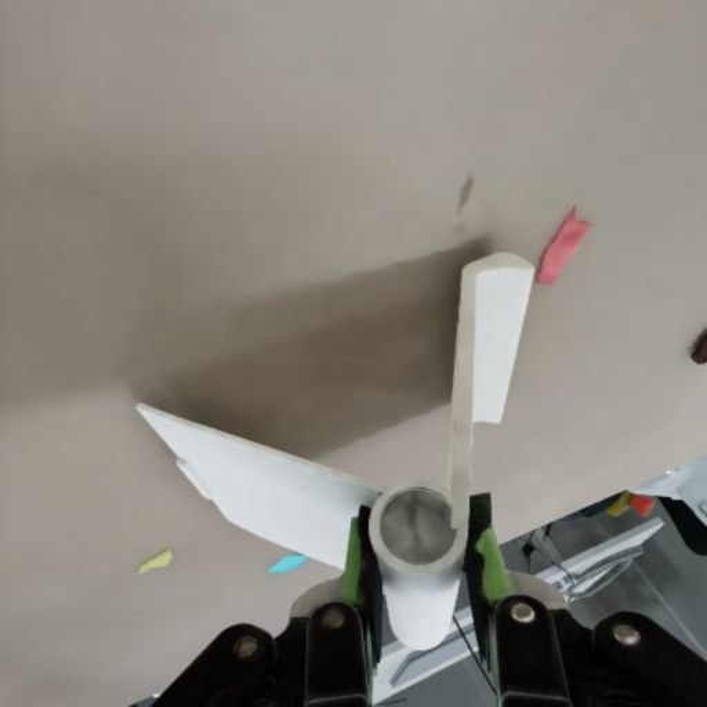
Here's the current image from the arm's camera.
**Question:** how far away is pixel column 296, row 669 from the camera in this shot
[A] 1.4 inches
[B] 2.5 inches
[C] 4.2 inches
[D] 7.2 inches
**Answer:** [C]

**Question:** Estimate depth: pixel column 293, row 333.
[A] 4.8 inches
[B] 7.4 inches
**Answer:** [B]

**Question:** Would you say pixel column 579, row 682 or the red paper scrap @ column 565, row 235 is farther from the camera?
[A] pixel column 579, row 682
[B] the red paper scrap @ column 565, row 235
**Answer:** [B]

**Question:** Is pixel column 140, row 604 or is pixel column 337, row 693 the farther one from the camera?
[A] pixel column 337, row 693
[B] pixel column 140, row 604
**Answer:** [B]

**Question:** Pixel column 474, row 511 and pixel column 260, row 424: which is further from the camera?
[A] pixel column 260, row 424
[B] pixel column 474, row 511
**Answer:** [A]

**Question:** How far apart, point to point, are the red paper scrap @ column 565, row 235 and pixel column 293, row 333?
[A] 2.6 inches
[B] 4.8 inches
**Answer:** [B]

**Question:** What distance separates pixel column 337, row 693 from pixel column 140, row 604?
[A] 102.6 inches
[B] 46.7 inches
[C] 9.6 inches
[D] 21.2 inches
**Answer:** [C]

